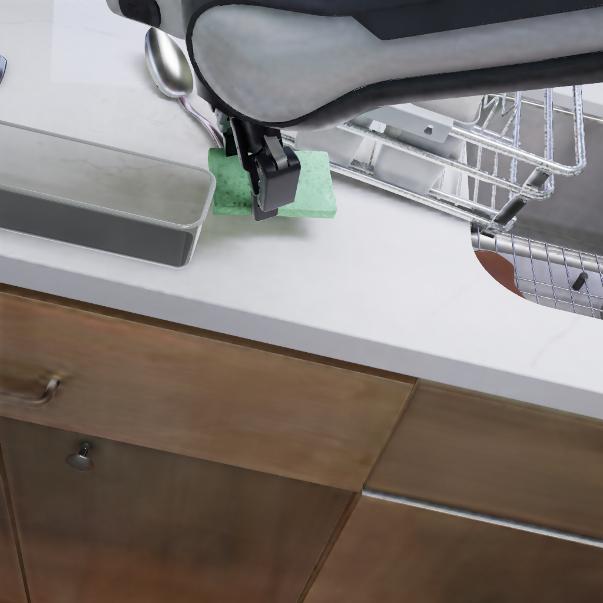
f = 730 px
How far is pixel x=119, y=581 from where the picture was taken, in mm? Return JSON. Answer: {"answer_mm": 1064}
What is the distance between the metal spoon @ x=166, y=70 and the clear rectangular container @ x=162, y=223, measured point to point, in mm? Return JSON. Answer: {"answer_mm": 308}
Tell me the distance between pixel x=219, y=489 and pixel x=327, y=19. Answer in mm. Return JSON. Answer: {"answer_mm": 647}
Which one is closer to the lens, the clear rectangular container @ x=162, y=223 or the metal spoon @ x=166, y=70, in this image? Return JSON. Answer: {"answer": "clear rectangular container"}
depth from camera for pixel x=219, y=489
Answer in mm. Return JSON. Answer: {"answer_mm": 836}
